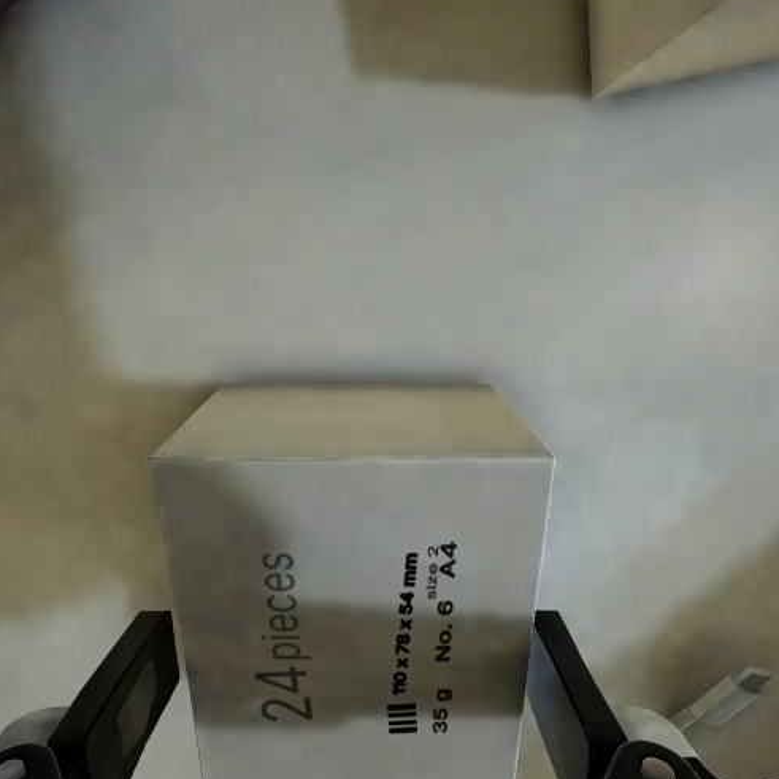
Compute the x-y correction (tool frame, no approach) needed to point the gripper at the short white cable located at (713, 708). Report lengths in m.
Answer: 0.120 metres to the right / 0.051 metres down
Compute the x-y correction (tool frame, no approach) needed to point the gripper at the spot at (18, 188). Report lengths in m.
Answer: 0.088 metres to the left / 0.111 metres up
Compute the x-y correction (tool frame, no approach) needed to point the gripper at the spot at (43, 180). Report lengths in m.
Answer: 0.081 metres to the left / 0.113 metres up
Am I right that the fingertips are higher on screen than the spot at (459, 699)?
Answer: yes
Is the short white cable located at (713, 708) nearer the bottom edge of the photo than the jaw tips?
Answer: yes
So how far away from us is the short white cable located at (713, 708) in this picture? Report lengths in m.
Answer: ~0.164 metres
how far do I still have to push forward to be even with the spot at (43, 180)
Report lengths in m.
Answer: ~0.023 metres
